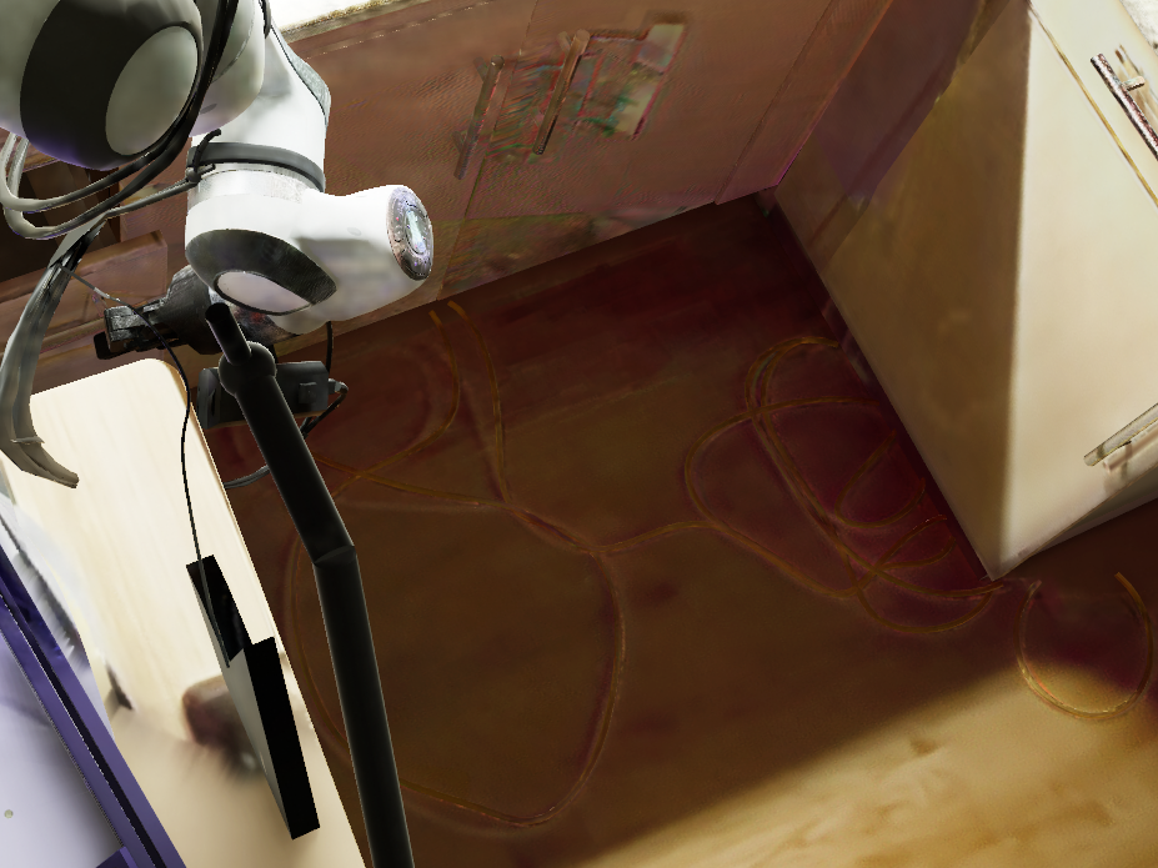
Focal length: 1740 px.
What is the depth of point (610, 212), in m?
2.126
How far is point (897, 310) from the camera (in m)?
2.094
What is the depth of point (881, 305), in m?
2.123
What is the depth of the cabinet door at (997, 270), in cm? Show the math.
Real size ≈ 44.8 cm
Edges: (911, 136), (1134, 482)
Apparent size = √((1134 - 911)² + (482 - 136)²) = 412 px
Depth = focal length × real size / apparent size = 1740 × 44.8 / 412 = 189.2 cm
